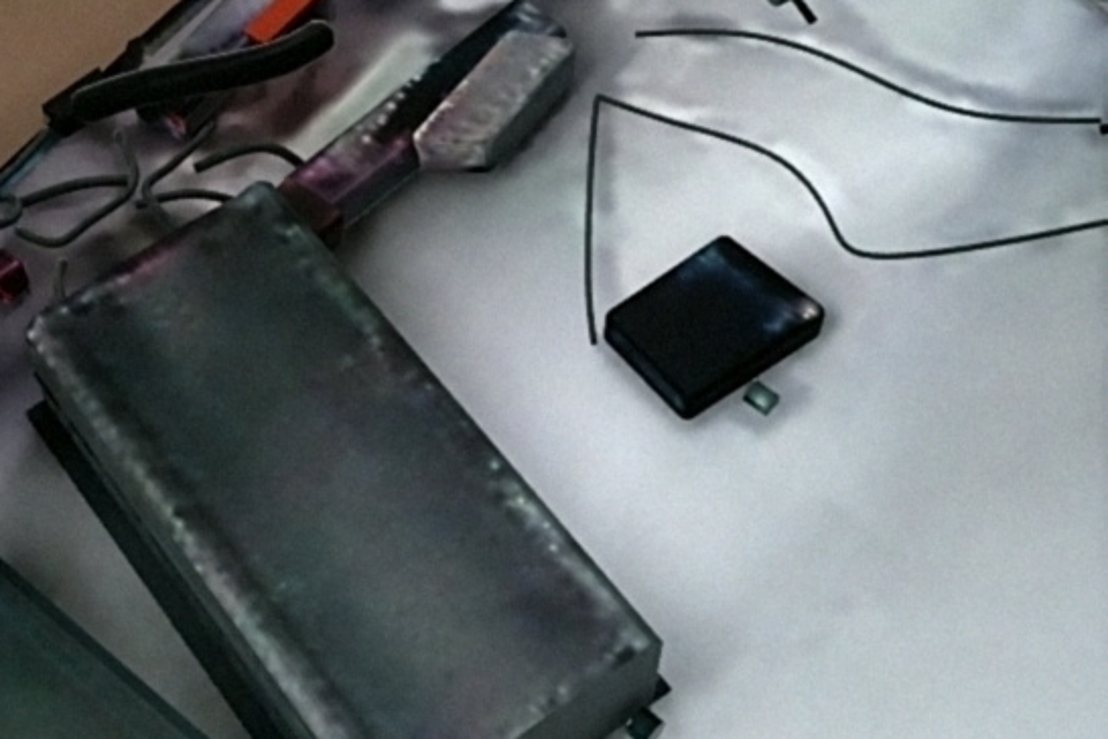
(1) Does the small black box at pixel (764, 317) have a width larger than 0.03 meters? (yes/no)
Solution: yes
